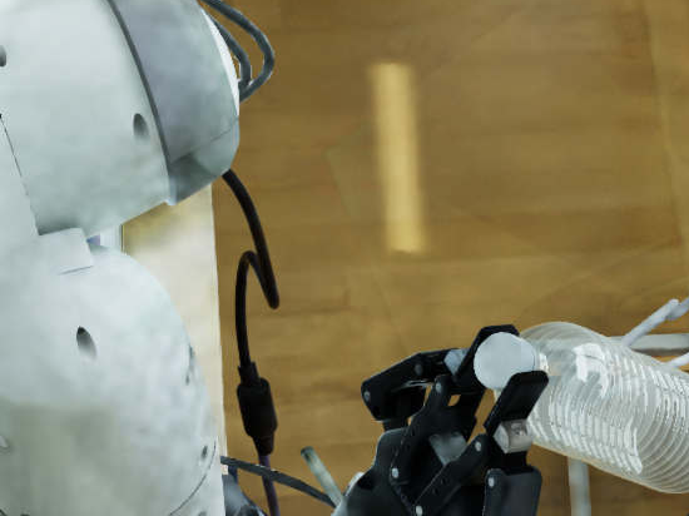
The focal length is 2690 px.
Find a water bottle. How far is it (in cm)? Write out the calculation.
Position in the image: (621, 420)
Edges: (596, 467), (640, 353)
Span in pixels = sqrt((640 - 596)**2 + (467 - 353)**2) = 122 px
Physical span ~ 6.4 cm
Distance from the camera = focal length * physical span / span in pixels = 2690 * 6.4 / 122 = 141.1 cm
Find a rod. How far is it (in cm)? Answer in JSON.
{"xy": [660, 314], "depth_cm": 177.3}
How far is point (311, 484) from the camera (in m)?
2.609
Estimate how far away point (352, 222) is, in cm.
278.9
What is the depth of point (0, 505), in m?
1.208
